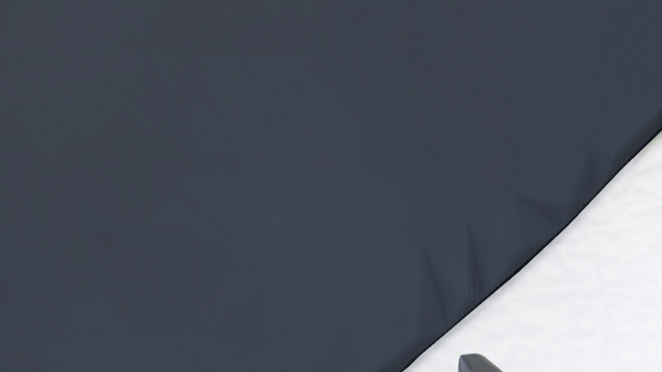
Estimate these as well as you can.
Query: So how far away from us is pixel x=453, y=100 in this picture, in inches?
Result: Roughly 8.4 inches
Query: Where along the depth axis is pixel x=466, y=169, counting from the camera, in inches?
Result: Roughly 8.3 inches
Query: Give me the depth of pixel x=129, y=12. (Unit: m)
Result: Roughly 0.221 metres
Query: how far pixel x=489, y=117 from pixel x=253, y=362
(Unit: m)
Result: Roughly 0.091 metres
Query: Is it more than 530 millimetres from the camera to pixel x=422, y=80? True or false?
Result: False
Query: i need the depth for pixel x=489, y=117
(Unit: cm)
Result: Roughly 21.3 centimetres
